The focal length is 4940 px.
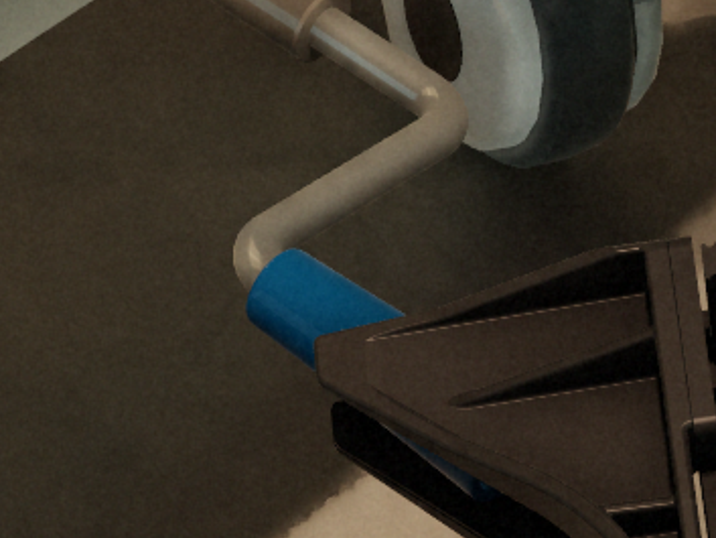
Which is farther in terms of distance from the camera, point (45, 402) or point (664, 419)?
point (45, 402)

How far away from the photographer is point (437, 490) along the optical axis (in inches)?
42.99

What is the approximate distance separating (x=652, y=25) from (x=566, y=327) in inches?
25.85

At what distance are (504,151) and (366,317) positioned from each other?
0.667 m

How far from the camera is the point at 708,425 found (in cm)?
103.4

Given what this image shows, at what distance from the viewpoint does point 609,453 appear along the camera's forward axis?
1053 mm

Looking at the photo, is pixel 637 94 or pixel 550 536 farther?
pixel 637 94

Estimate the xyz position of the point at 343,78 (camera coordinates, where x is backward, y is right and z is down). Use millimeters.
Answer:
(-1807, -5, -70)

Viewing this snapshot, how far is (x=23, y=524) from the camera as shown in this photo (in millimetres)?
1643

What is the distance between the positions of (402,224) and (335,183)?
615 millimetres

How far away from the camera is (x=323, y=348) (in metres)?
1.081

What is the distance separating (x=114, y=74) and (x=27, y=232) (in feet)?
0.290

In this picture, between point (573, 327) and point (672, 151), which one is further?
point (672, 151)

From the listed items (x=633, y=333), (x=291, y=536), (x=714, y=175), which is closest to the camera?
(x=633, y=333)

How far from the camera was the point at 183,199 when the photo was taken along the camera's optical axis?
69.14 inches

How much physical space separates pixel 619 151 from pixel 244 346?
6.76 inches

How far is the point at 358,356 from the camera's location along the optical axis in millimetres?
1077

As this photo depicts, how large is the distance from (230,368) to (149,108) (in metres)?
0.131

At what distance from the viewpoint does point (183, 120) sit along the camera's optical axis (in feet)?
5.856

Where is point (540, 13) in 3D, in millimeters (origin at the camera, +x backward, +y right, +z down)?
(-1697, 63, -88)

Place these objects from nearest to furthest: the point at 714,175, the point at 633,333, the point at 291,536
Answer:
the point at 633,333
the point at 291,536
the point at 714,175

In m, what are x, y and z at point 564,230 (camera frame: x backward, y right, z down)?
(-1.759, 0.074, -0.014)

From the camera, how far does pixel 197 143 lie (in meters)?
1.777
